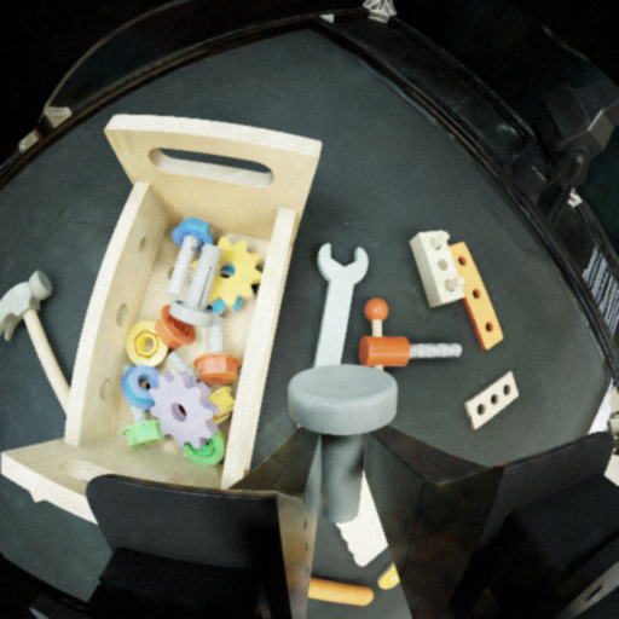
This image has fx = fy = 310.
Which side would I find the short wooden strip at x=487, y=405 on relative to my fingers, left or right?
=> Right.
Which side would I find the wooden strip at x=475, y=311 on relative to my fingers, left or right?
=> Right.
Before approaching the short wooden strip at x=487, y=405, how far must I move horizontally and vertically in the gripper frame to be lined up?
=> Right by 17.0cm, then down by 7.1cm.
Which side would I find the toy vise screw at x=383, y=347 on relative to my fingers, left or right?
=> Right.
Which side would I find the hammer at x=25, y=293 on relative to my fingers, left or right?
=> Left.
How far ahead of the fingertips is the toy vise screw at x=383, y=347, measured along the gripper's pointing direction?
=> Approx. 13.2cm.
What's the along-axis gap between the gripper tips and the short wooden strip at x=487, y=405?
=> Approx. 14.8cm.
